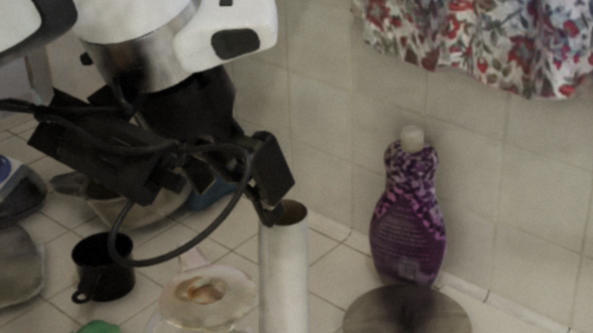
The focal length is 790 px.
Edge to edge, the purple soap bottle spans 83 mm.
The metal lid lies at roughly 955 mm from the camera.
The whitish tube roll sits 712 mm from the camera.
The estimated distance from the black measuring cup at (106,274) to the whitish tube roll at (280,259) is 387 mm.
